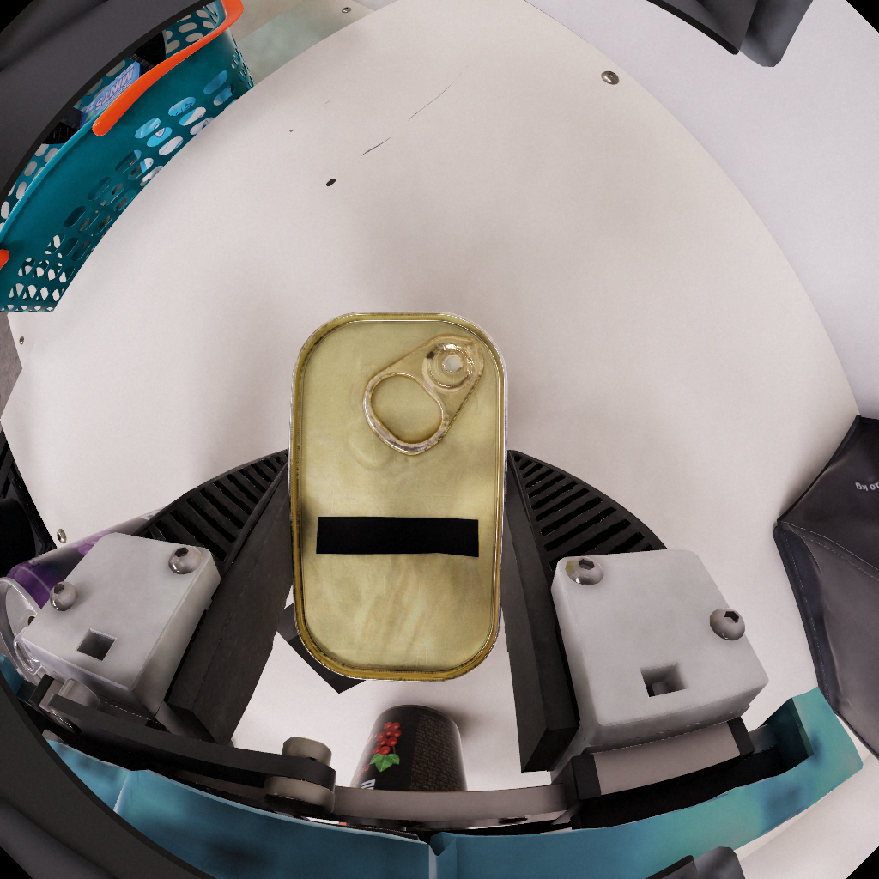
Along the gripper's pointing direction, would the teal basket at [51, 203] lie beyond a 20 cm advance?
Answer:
No
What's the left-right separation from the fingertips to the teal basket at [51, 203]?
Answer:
28.6 cm left
